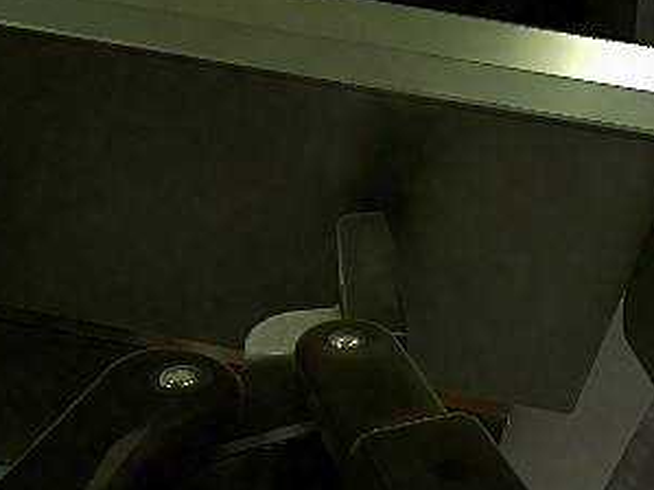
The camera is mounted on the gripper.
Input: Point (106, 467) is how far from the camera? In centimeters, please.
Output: 9.5 cm.
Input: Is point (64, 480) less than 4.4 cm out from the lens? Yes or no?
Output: No.
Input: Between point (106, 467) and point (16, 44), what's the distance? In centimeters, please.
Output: Around 7.5 cm.
